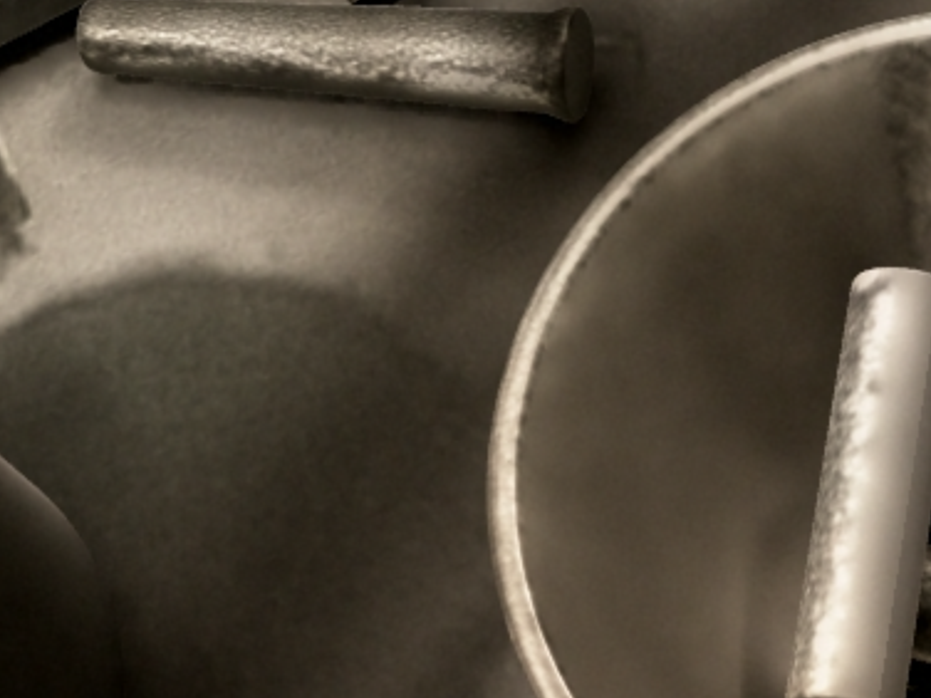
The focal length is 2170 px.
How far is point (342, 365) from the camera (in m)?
0.53
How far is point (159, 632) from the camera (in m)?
0.51
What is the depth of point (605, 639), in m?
0.45
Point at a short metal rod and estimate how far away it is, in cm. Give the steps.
Pixel: (533, 43)
Edge pixels: (79, 52), (594, 63)
Span in the image = sqrt((594 - 79)**2 + (63 - 52)**2) = 515 px
Physical span ~ 13.4 cm
Depth = focal length * physical span / span in the image = 2170 * 13.4 / 515 = 56.5 cm
